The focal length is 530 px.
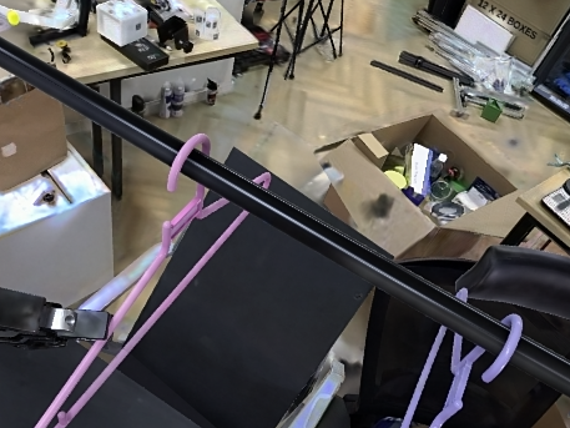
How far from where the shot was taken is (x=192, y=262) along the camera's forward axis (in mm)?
1287

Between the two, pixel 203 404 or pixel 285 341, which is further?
pixel 203 404

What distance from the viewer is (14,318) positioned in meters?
0.377

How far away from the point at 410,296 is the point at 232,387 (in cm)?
99.7

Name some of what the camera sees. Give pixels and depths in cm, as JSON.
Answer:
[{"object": "pink clothes hanger", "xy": [177, 226], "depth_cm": 44.3}, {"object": "clothes rack", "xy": [462, 311], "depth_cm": 36.0}]

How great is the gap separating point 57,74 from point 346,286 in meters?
0.839

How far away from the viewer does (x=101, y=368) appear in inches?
41.02

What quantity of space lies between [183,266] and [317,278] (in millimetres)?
341

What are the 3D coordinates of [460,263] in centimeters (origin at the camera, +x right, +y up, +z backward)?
(36.8, -10.5, -111.0)

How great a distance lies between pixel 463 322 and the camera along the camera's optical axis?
0.359 m

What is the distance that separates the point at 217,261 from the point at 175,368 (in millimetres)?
305

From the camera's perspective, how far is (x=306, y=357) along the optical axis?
1.199 m

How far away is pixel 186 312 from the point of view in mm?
1302

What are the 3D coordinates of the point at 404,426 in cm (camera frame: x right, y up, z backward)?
(11.3, -20.0, -49.6)

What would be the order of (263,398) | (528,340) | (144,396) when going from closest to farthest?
(528,340) → (144,396) → (263,398)

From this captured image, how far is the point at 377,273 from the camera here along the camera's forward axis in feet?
1.216

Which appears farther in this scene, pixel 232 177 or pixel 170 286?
pixel 170 286

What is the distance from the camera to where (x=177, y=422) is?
100.4cm
